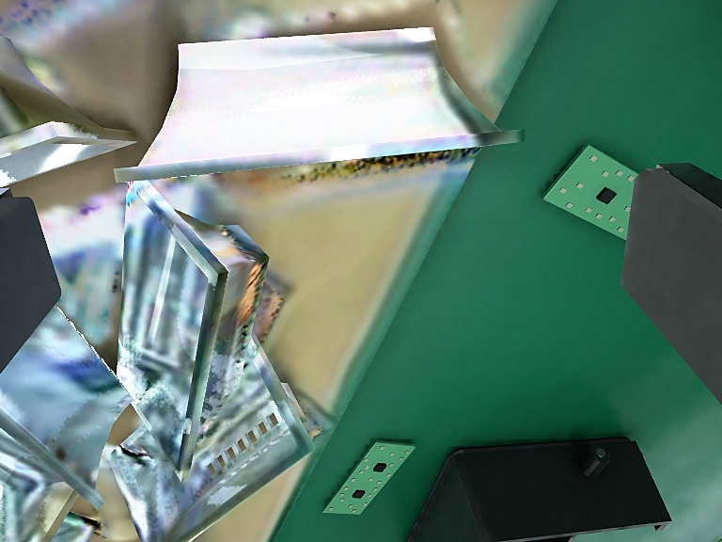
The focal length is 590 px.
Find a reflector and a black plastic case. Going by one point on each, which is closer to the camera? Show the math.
Reflector: at (166, 348), depth ≈ 14.4 cm
Black plastic case: at (562, 474), depth ≈ 22.2 cm
Compare the depths: 14.4 < 22.2
Closer: reflector
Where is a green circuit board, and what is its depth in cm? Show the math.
Position in the image: (590, 191)
Edges: (583, 219), (613, 159)
Apparent size = √((613 − 583)² + (219 − 159)²) = 67 px
Real size ≈ 1.8 cm
Depth = focal length × real size ÷ apparent size = 590 × 1.8 ÷ 67 = 15.9 cm
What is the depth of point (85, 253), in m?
0.127
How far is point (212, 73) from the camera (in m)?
0.094
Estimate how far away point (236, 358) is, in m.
0.139
